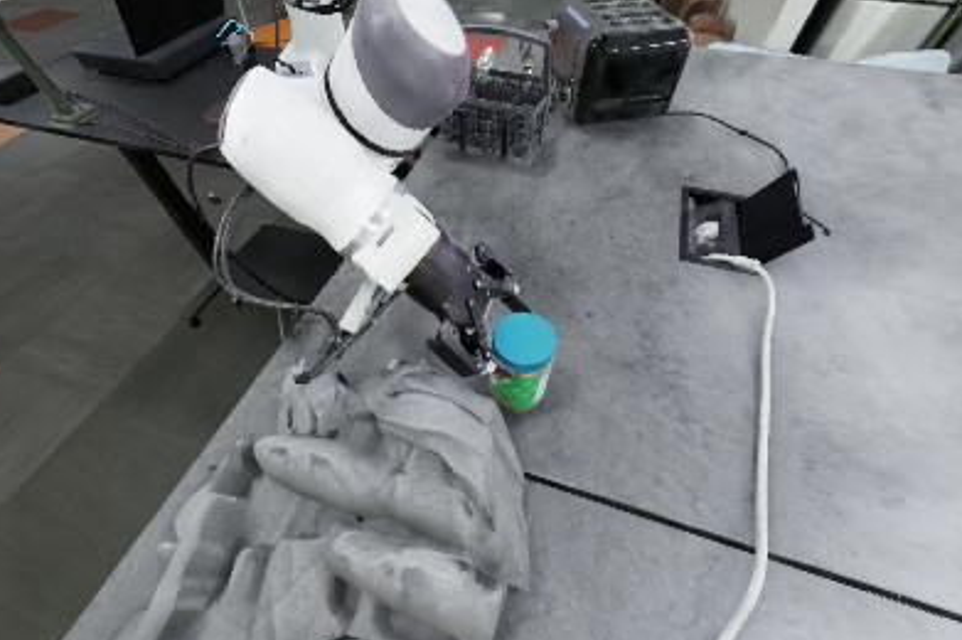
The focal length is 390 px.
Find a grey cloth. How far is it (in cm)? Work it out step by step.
Pixel: (353, 503)
Opposite edges: (162, 543), (528, 543)
Apparent size = 528 - 162 = 366 px
True size: about 38.2 cm
Distance = focal length * true size / apparent size = 390 * 38.2 / 366 = 40.7 cm
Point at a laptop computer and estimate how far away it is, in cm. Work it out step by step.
Pixel: (146, 40)
Opposite edges: (76, 57), (223, 2)
Apparent size = sqrt((223 - 76)^2 + (57 - 2)^2) = 157 px
True size: about 43.2 cm
Distance = focal length * true size / apparent size = 390 * 43.2 / 157 = 107.3 cm
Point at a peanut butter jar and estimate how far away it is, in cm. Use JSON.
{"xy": [505, 395], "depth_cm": 48.1}
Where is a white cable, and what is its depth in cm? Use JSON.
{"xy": [731, 624], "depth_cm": 36.9}
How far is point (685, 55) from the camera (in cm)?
83.7
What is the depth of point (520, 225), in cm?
73.7
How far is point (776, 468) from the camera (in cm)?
47.2
